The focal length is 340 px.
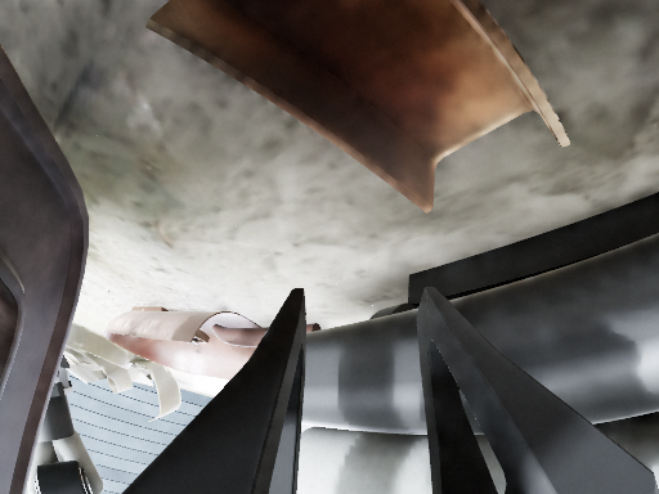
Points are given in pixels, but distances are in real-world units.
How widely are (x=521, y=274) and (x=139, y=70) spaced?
23.7 cm

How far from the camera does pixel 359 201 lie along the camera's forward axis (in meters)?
0.191

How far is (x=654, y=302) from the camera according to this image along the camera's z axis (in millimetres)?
77

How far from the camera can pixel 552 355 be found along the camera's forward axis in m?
0.101

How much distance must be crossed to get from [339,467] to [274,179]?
0.164m

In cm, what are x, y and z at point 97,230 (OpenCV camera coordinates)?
(-21.9, -1.5, 27.1)

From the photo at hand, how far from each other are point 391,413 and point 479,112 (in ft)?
0.464

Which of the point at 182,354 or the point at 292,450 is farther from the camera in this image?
the point at 182,354

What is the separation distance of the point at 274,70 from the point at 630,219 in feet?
0.663

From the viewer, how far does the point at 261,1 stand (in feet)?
0.308

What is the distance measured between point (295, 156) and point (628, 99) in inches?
6.40

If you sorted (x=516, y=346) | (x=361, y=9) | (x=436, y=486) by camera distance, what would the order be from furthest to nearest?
(x=516, y=346) > (x=361, y=9) > (x=436, y=486)

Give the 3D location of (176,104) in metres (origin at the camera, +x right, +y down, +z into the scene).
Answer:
(-0.073, -0.068, 0.143)

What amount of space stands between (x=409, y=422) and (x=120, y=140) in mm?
217

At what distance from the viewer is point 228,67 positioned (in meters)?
0.092

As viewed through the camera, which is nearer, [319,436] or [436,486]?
[436,486]

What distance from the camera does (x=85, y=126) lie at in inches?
6.16

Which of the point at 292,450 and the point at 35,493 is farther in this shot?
the point at 35,493

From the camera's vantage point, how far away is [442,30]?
0.095 metres

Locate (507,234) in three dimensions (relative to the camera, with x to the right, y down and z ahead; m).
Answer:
(0.113, -0.008, 0.196)

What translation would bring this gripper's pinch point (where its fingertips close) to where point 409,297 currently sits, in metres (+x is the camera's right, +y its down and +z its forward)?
(0.050, 0.022, 0.150)

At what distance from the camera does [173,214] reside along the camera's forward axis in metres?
0.228

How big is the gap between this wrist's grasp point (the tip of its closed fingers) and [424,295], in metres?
0.018

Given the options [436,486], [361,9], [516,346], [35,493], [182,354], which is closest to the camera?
[436,486]

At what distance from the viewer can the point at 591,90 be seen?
10.1cm

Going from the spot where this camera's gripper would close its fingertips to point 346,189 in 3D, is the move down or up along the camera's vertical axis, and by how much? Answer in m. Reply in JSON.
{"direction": "up", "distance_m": 0.047}

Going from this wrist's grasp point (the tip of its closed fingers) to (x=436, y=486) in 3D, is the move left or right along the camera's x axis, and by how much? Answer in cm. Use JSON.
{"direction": "right", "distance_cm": 1.9}
